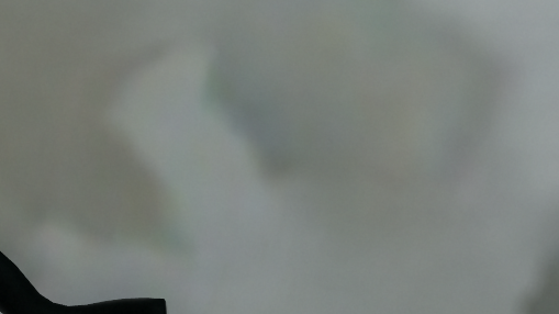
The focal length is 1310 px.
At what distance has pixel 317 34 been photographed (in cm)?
23.7

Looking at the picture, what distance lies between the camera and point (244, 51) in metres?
0.238

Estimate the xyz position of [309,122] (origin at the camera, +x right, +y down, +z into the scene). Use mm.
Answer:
(5, -6, 236)

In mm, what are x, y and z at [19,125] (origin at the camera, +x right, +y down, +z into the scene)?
(-48, -6, 242)

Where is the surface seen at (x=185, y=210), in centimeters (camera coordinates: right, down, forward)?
(-1.7, 1.0, 23.8)

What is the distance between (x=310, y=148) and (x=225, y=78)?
0.020 m

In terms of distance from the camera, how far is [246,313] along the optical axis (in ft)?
0.775

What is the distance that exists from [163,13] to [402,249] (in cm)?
6.1

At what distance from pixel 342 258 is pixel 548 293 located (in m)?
0.037

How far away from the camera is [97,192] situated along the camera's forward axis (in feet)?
0.788

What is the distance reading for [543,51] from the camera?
0.232 metres

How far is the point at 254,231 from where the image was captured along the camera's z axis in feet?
0.776

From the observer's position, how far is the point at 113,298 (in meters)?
0.239

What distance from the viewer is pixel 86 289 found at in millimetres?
240

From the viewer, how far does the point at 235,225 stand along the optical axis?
9.33 inches

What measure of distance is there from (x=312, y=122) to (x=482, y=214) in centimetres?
3.5

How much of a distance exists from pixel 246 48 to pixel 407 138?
0.033 m

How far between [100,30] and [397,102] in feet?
0.183
